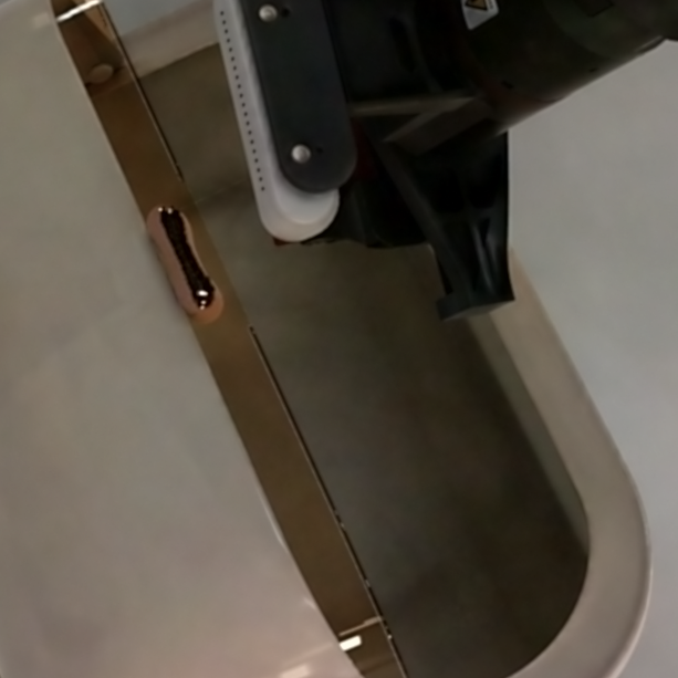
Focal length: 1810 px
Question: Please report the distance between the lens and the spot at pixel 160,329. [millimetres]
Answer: 609 mm.

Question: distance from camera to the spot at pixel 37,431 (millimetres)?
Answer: 618 mm.

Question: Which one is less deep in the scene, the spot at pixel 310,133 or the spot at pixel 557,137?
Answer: The spot at pixel 310,133.

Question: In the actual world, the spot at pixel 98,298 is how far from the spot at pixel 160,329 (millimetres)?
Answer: 26 mm.

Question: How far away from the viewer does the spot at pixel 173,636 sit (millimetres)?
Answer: 583 mm.

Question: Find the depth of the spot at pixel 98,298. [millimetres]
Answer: 617 mm.

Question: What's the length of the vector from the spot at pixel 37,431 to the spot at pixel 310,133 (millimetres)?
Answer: 150 mm.

